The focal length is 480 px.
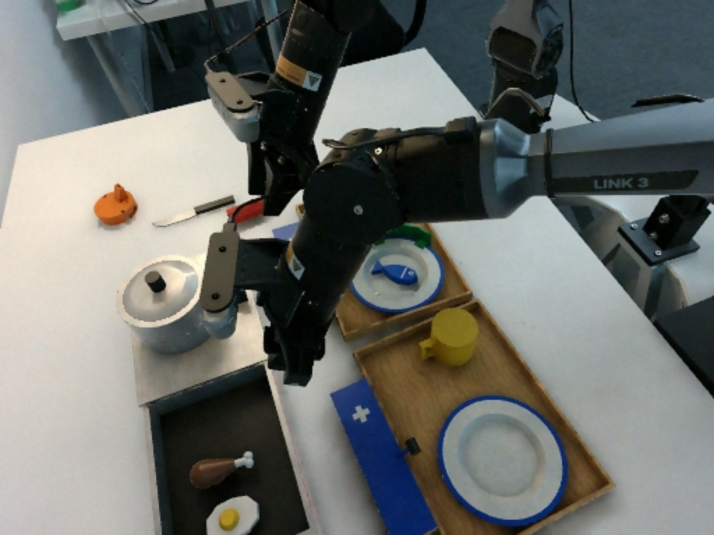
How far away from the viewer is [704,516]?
1.445ft

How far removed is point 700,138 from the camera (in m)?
0.215

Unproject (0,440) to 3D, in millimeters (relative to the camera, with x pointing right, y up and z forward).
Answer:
(-397, -194, 533)

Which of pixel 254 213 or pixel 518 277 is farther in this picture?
pixel 254 213

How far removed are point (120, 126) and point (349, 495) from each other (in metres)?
0.775

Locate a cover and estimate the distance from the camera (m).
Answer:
(159,308), 0.487 m

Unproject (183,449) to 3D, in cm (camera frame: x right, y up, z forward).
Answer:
(-18.0, -18.8, 49.5)

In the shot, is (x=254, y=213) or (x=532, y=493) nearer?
(x=532, y=493)

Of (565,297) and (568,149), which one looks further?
(565,297)

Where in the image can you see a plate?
[504, 471]

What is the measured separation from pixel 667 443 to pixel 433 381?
0.784ft

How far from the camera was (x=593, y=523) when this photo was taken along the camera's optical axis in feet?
1.455

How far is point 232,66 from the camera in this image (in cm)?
112.0

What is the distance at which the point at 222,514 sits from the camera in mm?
443

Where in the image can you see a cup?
[459,325]

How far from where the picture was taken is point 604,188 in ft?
0.799

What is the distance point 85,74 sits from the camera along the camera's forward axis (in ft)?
4.613

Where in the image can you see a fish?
(392, 273)

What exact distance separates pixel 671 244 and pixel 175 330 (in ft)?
2.045

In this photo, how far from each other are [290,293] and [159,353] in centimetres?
24.0

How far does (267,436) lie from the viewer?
0.497m
